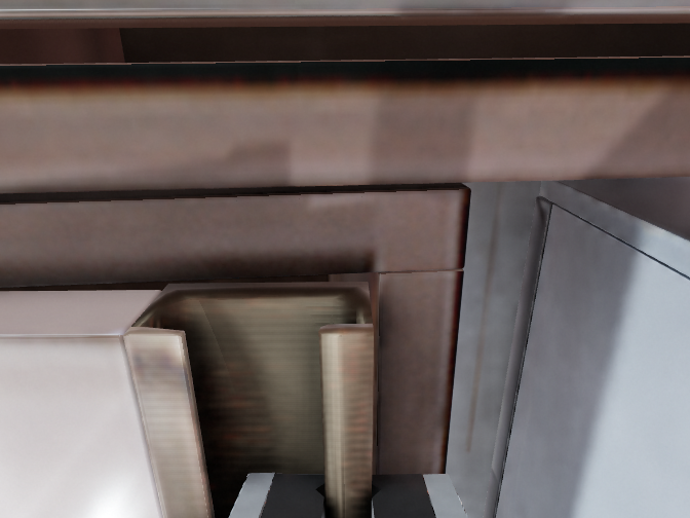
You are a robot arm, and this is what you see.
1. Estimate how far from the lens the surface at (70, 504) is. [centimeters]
The surface at (70, 504) sits about 7.8 centimeters away.
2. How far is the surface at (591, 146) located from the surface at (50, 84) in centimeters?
Close to 8.6 centimeters.
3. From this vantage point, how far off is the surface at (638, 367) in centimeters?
The depth is 28.8 centimeters.
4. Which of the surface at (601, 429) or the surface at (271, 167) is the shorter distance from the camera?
Looks like the surface at (271, 167).
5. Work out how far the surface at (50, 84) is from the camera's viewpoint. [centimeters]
About 6.7 centimeters from the camera.
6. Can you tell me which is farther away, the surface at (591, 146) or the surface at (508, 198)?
The more distant is the surface at (508, 198).
